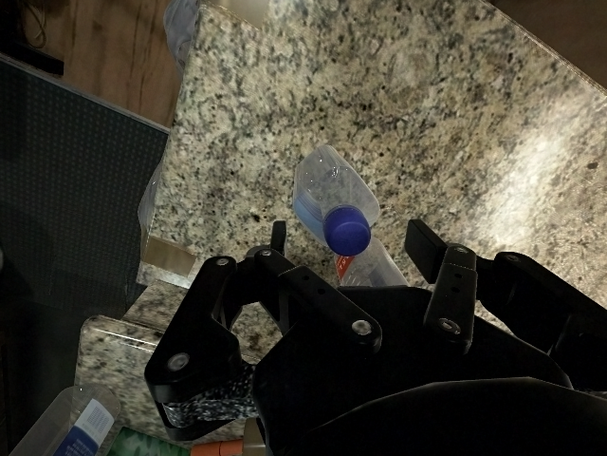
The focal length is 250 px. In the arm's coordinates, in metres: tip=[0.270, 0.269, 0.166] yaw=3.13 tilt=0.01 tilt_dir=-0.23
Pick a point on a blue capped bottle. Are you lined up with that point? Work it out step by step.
Blue capped bottle: at (321, 168)
Spot straight below the gripper: (320, 171)
Gap right in the image: about -0.008 m
Gap up in the image: about 0.026 m
Image right, in the arm's axes = (cos(yaw), sin(yaw)) = (cos(3.13), sin(3.13)) = (-1.000, 0.012)
Image up, in the arm's axes = (-sin(yaw), cos(yaw)) = (-0.012, -1.000)
Move = gap right * image right + gap up * image up = -0.008 * (-1.000, 0.012) + 0.026 * (-0.012, -1.000) = (0.008, -0.026) m
Target = tip + move = (0.270, 0.269) + (0.008, -0.026) = (0.278, 0.243) m
Distance to move = sqrt(0.008^2 + (-0.026)^2) = 0.027 m
Lined up (within 0.02 m)? 0.027 >= 0.02, so no
